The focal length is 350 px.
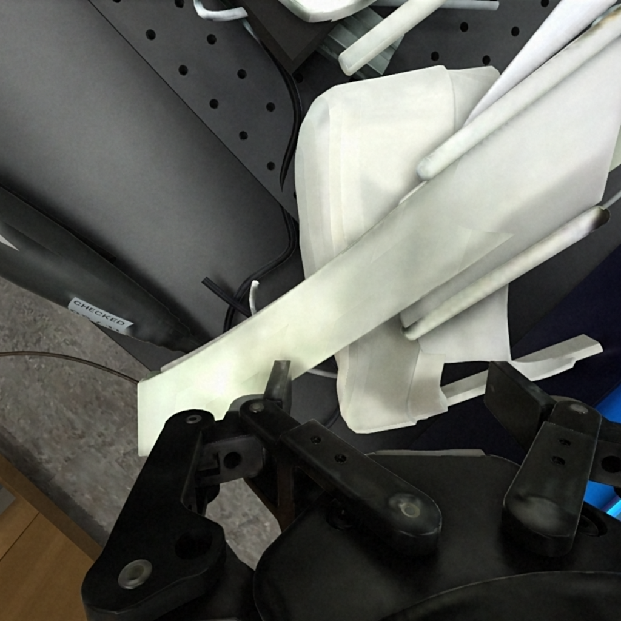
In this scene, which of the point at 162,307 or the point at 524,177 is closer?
the point at 524,177

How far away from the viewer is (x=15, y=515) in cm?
91.7

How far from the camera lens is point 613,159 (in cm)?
16.1

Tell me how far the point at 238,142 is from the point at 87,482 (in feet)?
4.141

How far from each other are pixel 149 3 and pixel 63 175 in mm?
118

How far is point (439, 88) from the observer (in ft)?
0.493

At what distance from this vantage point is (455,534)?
0.071 m

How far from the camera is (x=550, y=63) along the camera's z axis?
0.142 m

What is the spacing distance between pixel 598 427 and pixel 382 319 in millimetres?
82

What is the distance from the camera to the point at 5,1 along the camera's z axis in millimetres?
213

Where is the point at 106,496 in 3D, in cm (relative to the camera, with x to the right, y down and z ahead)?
(-64.5, 58.8, 112.2)

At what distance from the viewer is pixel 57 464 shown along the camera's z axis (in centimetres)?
108.0

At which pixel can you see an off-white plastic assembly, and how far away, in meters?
[383,272], 0.157 meters

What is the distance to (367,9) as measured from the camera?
7.91 inches

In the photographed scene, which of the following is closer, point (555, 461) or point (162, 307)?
point (555, 461)

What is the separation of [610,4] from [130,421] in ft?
4.053

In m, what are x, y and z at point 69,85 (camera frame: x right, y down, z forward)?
(-0.154, -0.144, 0.227)

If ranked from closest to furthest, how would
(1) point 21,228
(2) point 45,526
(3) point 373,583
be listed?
(3) point 373,583 < (1) point 21,228 < (2) point 45,526
